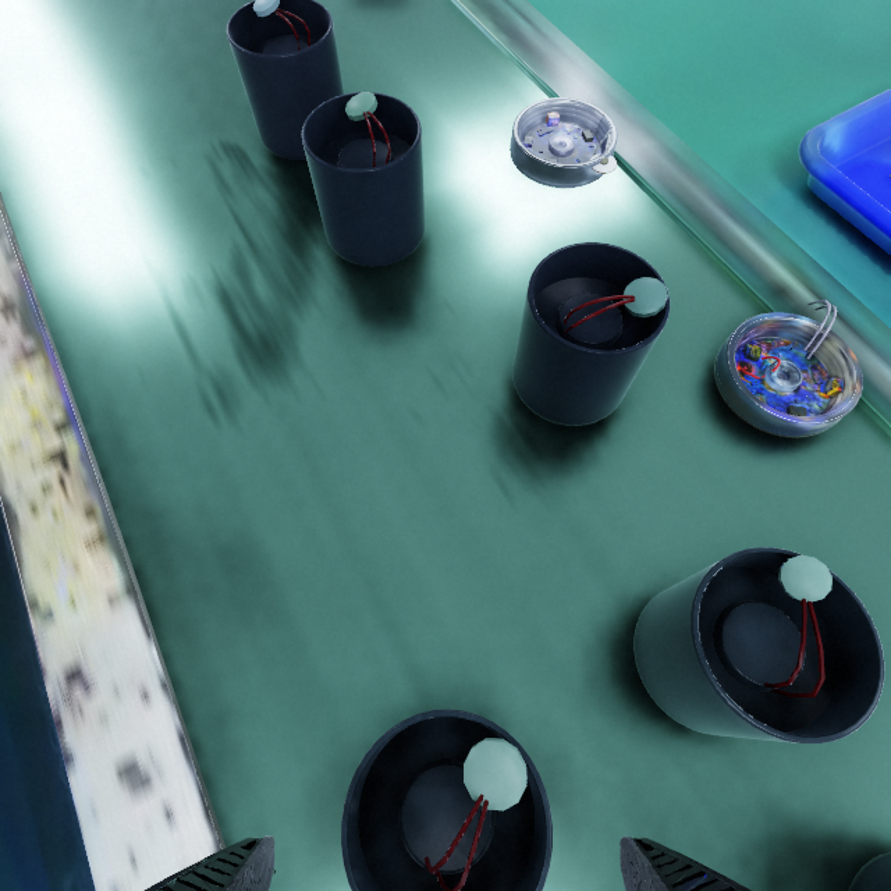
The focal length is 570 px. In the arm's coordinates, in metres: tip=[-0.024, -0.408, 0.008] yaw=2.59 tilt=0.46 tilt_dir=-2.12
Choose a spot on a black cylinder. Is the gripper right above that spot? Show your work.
Black cylinder: pixel (759, 659)
Spot straight below the gripper: (446, 795)
Gap right in the image ~ 0.111 m
Gap up in the image ~ 0.041 m
Image right, in the arm's axes = (cos(yaw), sin(yaw)) = (cos(2.59), sin(2.59)) = (-0.852, 0.524)
Image up, in the arm's axes = (-sin(yaw), cos(yaw)) = (-0.524, -0.852)
Move = gap right * image right + gap up * image up = 0.111 * (-0.852, 0.524) + 0.041 * (-0.524, -0.852) = (-0.116, 0.023) m
New position = tip + move = (-0.024, -0.408) + (-0.116, 0.023) = (-0.140, -0.385) m
Length of the move = sqrt((-0.116)**2 + 0.023**2) = 0.118 m
Lined up (within 0.02 m)? 0.118 >= 0.02, so no
